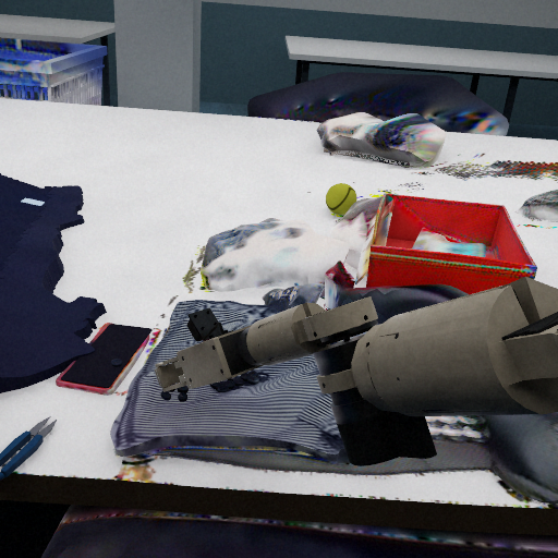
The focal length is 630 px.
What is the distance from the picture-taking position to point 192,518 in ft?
2.182

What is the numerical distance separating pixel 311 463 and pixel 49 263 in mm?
576

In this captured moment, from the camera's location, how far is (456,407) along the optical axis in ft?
1.153

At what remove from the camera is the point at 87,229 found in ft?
4.096

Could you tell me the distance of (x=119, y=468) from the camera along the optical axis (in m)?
0.660

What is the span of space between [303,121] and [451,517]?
1.906 m

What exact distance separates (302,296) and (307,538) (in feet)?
1.255

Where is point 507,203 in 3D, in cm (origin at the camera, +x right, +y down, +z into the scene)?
(58.7, -19.5, 160.8)

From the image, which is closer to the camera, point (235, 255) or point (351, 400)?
point (351, 400)

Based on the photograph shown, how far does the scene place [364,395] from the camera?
1.409 feet

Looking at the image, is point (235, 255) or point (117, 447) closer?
point (117, 447)

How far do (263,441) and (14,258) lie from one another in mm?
547

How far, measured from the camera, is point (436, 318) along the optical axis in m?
0.356

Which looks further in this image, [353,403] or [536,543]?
[536,543]

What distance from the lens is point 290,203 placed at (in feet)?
4.871

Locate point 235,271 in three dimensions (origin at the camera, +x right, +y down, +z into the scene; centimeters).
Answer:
(-7.1, -1.2, 102.7)

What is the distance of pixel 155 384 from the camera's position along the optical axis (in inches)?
30.31
